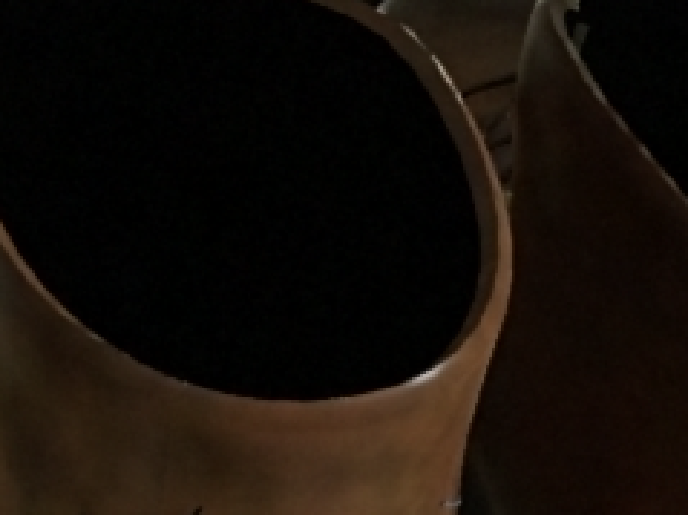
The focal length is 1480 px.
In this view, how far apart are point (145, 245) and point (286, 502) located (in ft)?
0.578

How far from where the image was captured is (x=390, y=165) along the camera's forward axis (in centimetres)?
19.7

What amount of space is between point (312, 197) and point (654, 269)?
0.067 m

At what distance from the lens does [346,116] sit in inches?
7.98

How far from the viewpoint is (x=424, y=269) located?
0.639 feet

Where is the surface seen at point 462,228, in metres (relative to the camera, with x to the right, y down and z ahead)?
(0.014, -0.003, 0.178)

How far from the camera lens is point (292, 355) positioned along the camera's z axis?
35.3cm

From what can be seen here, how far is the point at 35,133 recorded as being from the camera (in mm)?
246

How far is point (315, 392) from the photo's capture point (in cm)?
34.1

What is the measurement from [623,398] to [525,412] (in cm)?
3.8

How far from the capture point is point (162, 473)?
0.162m

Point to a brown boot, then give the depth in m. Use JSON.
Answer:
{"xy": [280, 199], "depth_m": 0.241}

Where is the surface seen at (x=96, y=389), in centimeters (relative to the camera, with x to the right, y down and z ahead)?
(-2.7, 1.4, 15.7)

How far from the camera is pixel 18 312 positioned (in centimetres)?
16.2
